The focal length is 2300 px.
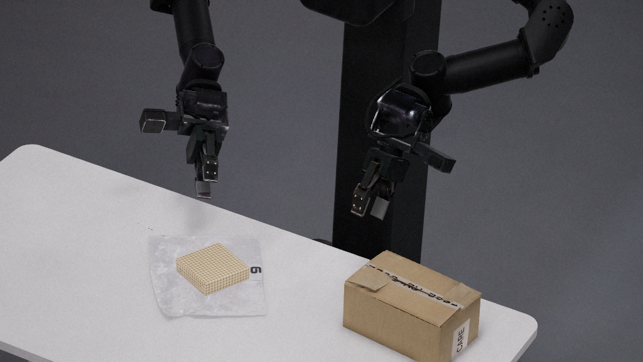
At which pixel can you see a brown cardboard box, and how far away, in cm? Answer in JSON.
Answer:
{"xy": [388, 285], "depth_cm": 429.7}

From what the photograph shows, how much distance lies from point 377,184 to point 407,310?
0.824 feet

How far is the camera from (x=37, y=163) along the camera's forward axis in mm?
4784

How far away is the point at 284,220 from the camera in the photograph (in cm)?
608.0

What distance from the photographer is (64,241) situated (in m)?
4.553

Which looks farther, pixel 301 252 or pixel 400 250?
pixel 400 250

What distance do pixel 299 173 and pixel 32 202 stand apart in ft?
5.580

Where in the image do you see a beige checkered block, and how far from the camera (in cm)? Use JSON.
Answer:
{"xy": [219, 271], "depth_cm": 442.9}

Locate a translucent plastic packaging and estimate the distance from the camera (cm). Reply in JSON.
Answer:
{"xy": [163, 253], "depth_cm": 452.5}

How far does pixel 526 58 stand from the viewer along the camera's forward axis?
4.352 meters

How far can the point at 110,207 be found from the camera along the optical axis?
4659mm

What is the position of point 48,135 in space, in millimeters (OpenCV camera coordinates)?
(-755, -126, 6377)

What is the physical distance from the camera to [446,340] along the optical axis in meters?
4.235

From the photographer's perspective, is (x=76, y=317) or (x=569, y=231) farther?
(x=569, y=231)

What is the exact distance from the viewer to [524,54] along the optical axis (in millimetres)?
4353

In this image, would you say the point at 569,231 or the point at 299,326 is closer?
the point at 299,326

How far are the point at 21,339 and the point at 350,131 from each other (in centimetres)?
106.4

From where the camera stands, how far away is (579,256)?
6009 millimetres

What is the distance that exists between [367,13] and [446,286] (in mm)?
654

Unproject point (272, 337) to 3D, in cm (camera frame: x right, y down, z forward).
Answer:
(-9.2, 29.3, 432.0)
